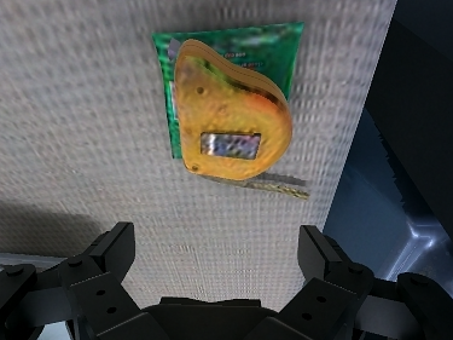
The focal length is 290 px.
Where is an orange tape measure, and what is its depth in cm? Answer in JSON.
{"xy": [247, 110], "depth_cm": 15.4}
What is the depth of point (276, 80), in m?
0.18
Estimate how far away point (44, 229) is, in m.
0.31
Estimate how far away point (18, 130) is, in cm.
21.9
